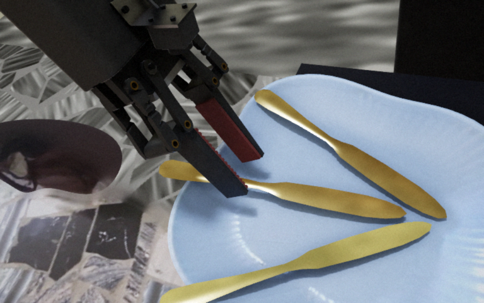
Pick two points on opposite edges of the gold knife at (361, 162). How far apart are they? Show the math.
Actual size: about 21.0 cm
Opposite edges: (255, 93), (446, 217)
Apparent size = sqrt((446 - 255)^2 + (217 - 93)^2) = 228 px
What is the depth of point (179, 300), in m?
0.29
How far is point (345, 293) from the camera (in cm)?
29.1
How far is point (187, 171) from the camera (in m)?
0.37
